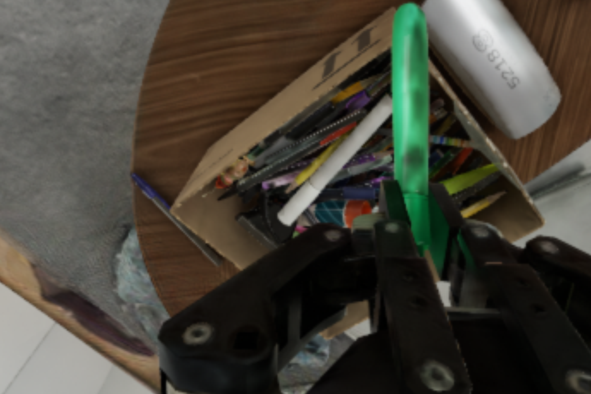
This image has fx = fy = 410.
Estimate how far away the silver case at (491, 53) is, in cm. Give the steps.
Physical size ≈ 6.8 cm
Endpoints: (455, 80), (522, 30)
Size in pixels = √((522 − 455)² + (80 − 30)²) = 84 px
Depth = focal length × physical size / size in pixels = 410 × 6.8 / 84 = 33.2 cm
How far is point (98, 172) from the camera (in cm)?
101.9
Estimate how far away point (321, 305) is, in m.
0.12
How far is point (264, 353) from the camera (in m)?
0.08
